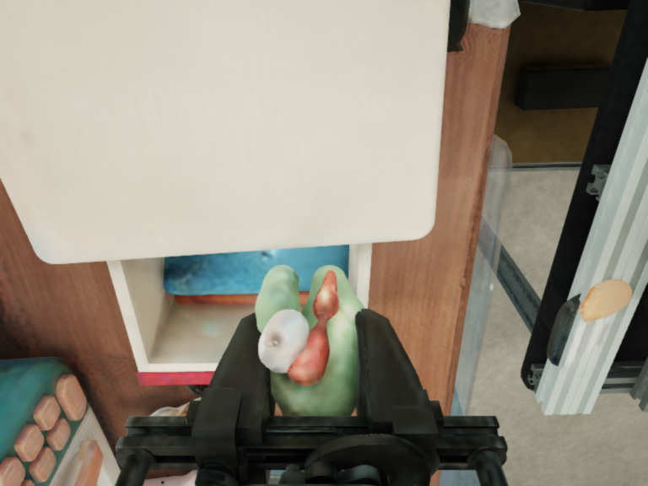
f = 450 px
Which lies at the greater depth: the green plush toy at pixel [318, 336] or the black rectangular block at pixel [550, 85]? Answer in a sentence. The black rectangular block is deeper.
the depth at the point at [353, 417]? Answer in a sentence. It's roughly 0.123 metres from the lens.
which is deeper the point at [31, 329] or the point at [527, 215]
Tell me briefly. The point at [527, 215], by depth.
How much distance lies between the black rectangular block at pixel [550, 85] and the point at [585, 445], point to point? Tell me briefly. Approximately 1.303 metres.
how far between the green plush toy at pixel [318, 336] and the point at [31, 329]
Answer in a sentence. That's roughly 0.275 metres.
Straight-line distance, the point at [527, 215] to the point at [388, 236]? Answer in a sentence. The distance is about 0.973 metres.
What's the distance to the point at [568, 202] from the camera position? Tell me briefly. Estimated at 1.020 metres.
